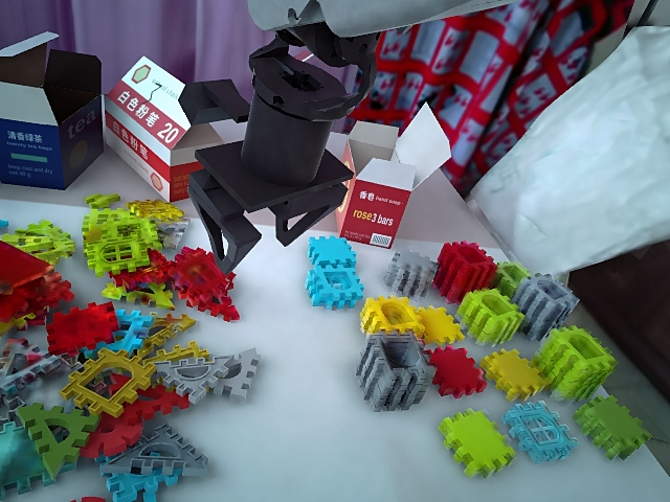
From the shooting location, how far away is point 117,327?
385mm

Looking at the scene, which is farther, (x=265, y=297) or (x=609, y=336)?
(x=609, y=336)

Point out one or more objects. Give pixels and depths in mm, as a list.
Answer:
- yellow frame tile (108, 357): 360 mm
- blue tile (137, 482): 303 mm
- red carton (367, 151): 662 mm
- red gear tile (118, 433): 319 mm

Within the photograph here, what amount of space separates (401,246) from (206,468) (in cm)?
38.6

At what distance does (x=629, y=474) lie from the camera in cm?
41.0

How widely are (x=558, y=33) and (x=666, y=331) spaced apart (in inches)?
29.56

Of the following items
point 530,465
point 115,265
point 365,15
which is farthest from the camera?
point 115,265

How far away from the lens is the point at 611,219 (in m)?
0.609

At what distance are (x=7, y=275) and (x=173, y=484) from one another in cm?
20.1

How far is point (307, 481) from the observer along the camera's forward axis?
34.0cm

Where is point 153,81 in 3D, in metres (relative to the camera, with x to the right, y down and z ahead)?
(-0.231, -0.217, 0.600)

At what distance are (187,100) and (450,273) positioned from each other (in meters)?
0.330

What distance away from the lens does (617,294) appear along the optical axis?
4.020ft

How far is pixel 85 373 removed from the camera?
0.345 metres

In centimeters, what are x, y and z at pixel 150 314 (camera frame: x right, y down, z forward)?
(-16.4, 5.6, 41.9)

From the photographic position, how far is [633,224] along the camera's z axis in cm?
59.5

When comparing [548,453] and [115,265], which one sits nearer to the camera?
[548,453]

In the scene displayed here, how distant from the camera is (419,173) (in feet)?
1.880
